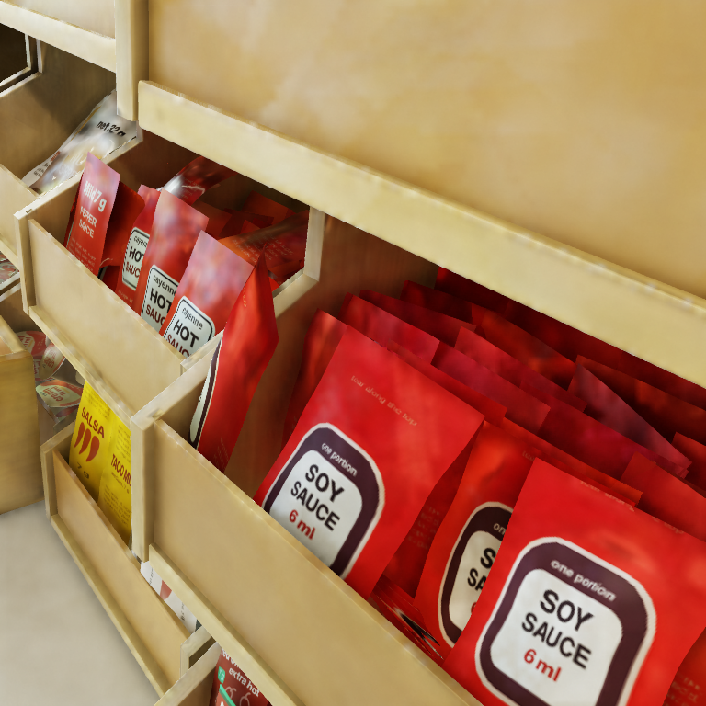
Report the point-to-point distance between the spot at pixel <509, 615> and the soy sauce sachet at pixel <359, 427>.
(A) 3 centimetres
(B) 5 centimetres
B
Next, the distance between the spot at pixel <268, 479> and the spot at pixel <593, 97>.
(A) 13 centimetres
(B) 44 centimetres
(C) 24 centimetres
A
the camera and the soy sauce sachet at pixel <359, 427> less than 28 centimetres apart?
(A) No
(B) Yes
B
